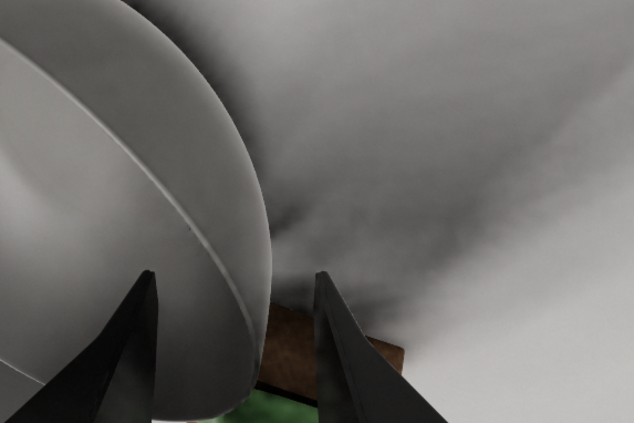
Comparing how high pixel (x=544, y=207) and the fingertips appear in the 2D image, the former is higher.
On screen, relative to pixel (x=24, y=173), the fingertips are lower.
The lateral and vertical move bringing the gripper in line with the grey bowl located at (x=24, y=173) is 9.3 cm left and 0.3 cm up.
